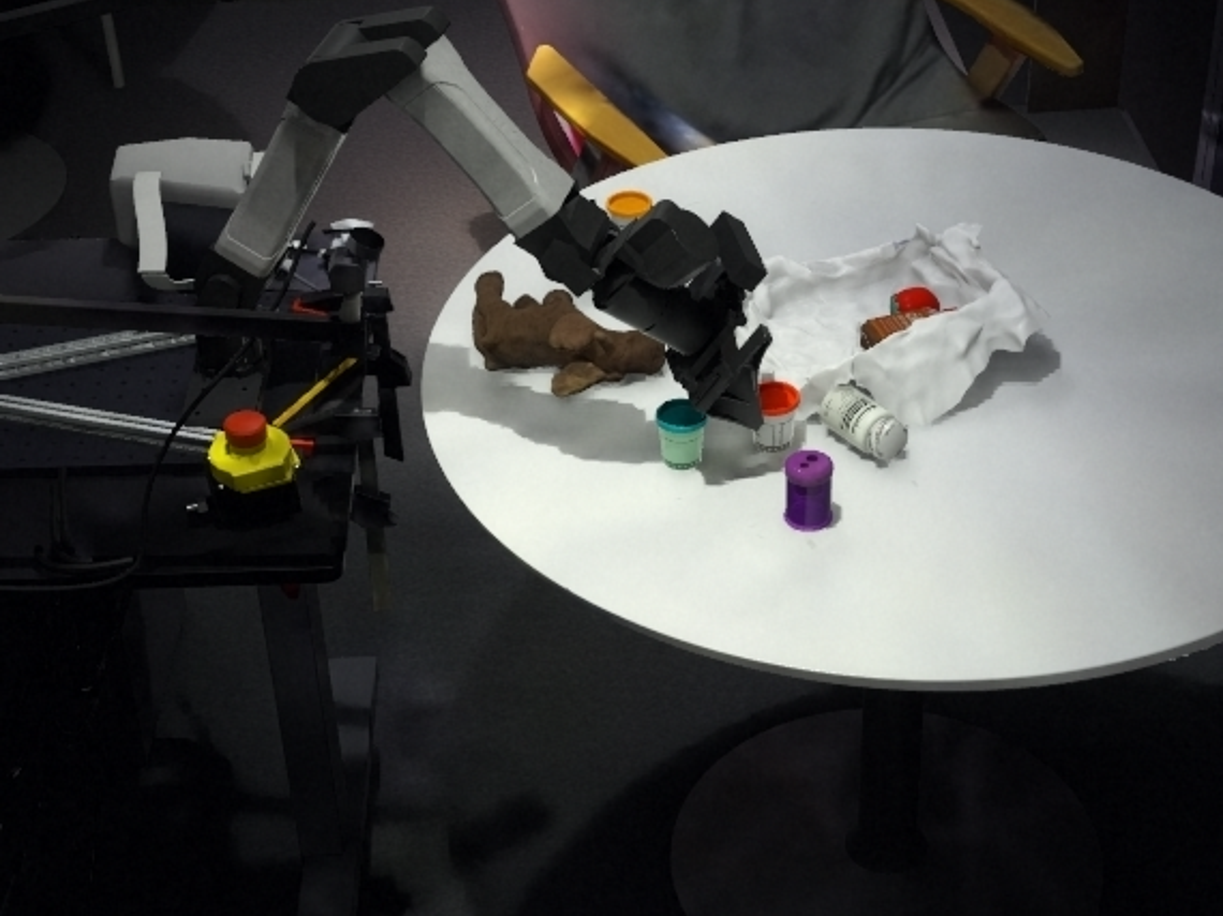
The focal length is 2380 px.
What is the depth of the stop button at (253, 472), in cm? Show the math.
Physical size ≈ 10.9 cm
Edge pixels: (238, 412), (265, 520)
Apparent size = sqrt((265 - 238)^2 + (520 - 412)^2) = 111 px
Depth = focal length * physical size / apparent size = 2380 * 10.9 / 111 = 233.7 cm
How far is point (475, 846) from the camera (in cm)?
290.2
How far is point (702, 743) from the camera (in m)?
3.052
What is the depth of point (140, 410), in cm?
234.1
